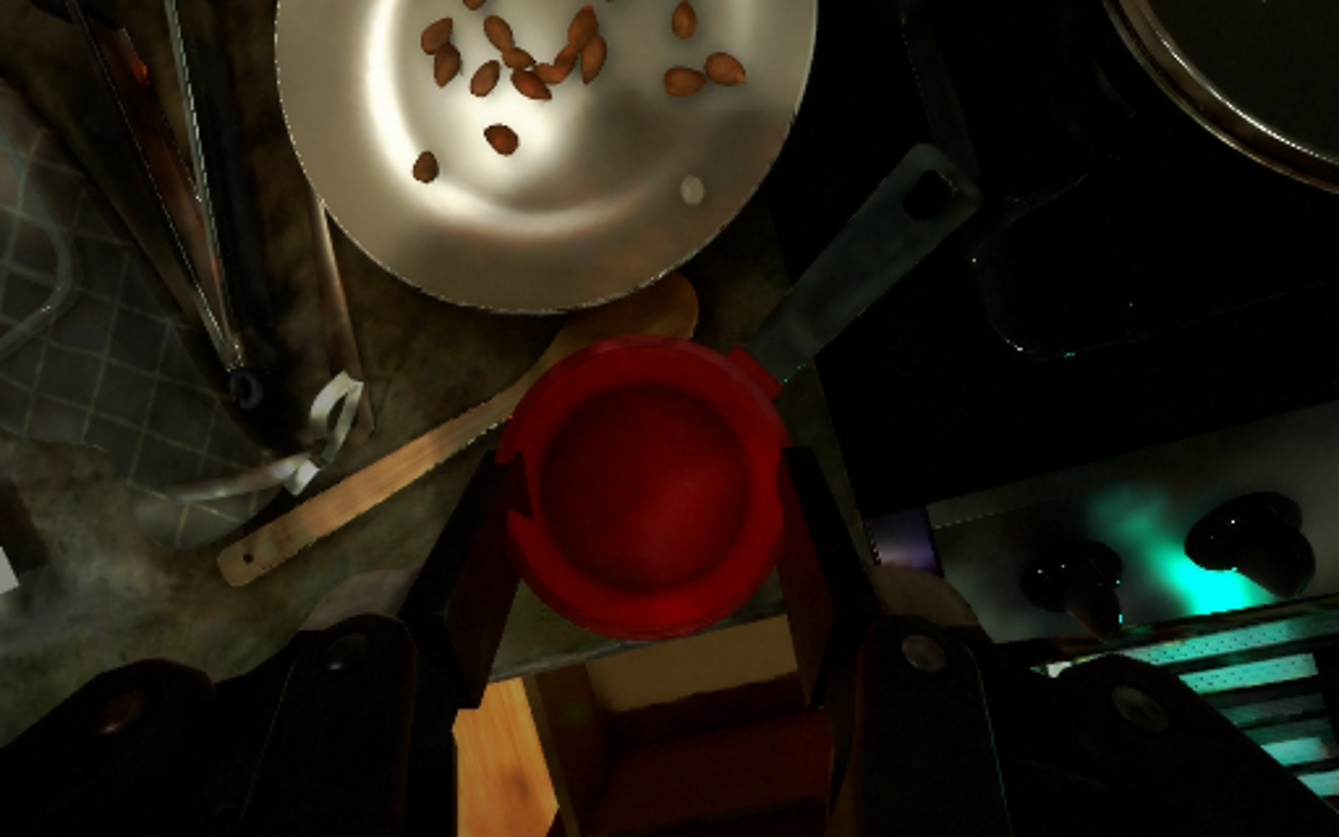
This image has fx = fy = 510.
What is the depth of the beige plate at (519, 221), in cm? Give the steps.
Physical size ≈ 23.1 cm
Edges: (298, 158), (776, 158)
Size in the image = 776 - 298 = 478 px
Depth = focal length × physical size / size in the image = 510 × 23.1 / 478 = 24.6 cm
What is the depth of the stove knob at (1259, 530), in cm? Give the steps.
Physical size ≈ 4.2 cm
Edges: (1243, 575), (1274, 492)
Size in the image = √((1274 - 1243)² + (575 - 492)²) = 89 px
Depth = focal length × physical size / size in the image = 510 × 4.2 / 89 = 24.1 cm
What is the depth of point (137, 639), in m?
0.298
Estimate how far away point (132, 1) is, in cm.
28.5
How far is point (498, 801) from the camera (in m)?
1.260
